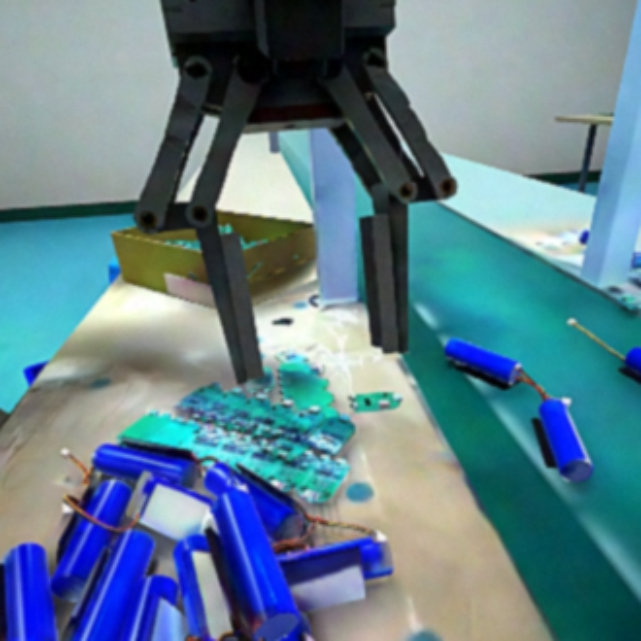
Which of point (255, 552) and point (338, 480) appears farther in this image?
point (338, 480)

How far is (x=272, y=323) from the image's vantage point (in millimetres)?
525

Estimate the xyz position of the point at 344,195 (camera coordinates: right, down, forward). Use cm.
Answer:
(2.8, -12.6, 52.9)

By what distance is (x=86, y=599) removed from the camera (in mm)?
204

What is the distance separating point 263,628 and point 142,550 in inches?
3.68

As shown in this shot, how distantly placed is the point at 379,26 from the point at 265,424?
9.69 inches

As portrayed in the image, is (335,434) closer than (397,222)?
No

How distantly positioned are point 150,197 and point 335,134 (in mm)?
85

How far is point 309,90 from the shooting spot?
0.196 metres

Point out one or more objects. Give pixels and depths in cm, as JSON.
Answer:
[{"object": "pale blue post", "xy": [325, 166], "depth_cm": 51.6}]

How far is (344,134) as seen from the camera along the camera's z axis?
0.734 feet

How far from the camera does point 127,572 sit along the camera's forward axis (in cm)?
22.4

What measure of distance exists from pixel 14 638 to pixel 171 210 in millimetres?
187

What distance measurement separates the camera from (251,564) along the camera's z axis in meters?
0.191

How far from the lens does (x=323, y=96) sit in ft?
0.647

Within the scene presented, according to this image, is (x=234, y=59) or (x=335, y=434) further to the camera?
(x=335, y=434)

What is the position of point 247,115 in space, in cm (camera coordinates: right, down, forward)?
(-2.5, -7.2, 18.8)

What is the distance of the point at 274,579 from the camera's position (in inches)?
7.30
